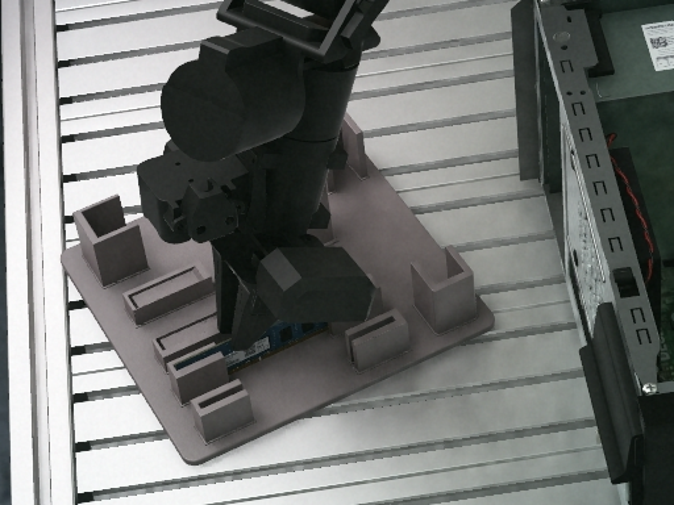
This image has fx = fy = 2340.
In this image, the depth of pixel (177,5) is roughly 1.7 m.
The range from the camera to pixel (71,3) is 1.7 m.
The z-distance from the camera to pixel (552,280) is 1.5 m.
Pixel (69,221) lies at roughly 1.6 m from the camera.
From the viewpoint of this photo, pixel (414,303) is 1.5 m away.
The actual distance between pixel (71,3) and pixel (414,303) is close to 0.4 m.
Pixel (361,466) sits 1.4 m from the camera.
